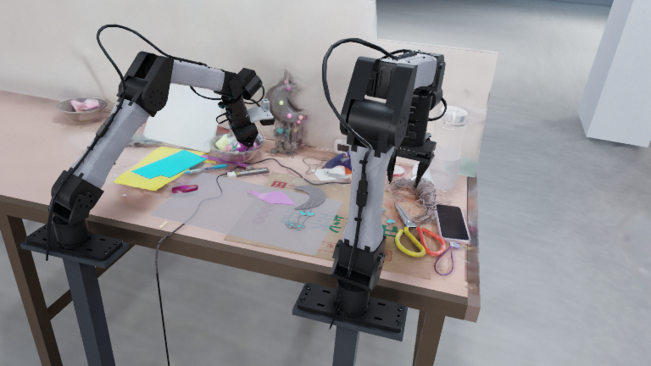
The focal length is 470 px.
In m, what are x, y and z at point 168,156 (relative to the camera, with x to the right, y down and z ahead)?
(-0.488, -0.083, 1.444)

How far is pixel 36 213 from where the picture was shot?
1.146 m

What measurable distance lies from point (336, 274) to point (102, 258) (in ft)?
1.630

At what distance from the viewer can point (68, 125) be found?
1.617m

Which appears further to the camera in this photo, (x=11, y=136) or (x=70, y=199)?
(x=11, y=136)

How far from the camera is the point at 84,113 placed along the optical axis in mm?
1601

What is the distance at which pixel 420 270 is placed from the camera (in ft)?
3.333

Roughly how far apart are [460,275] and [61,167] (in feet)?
3.713

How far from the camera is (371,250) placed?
80.7cm

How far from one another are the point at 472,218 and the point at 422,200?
0.138 meters

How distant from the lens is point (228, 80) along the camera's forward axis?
121.5 cm

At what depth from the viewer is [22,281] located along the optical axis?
1372mm

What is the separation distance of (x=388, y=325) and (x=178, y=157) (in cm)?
88.8

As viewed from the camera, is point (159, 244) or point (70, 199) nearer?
point (70, 199)

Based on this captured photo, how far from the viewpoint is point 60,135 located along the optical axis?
5.059ft

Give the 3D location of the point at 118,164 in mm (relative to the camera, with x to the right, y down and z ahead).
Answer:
(-614, -54, 1378)
